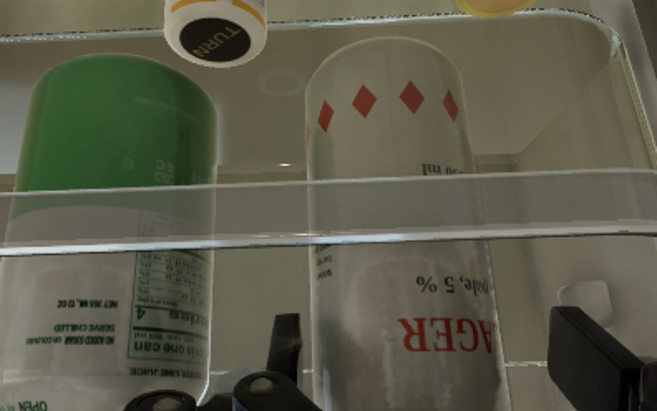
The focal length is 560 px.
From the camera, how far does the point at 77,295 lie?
0.15m

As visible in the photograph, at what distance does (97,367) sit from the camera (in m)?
0.14

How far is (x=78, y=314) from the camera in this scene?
14.6 centimetres

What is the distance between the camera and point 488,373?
0.15 m

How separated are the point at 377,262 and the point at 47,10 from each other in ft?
0.94

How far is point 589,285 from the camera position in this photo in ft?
0.68

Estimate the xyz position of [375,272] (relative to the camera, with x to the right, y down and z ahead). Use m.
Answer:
(0.012, 0.018, 0.153)

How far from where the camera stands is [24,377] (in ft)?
0.46

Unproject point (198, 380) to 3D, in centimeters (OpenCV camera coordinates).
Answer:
(-3.9, 5.2, 16.4)

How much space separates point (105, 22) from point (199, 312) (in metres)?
0.23

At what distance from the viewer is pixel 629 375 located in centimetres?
12.5

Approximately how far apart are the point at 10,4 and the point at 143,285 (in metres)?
0.27

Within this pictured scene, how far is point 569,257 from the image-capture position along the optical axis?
0.23 m

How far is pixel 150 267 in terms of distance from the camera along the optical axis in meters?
0.16

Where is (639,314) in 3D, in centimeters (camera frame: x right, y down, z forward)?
(10.2, 3.6, 19.1)
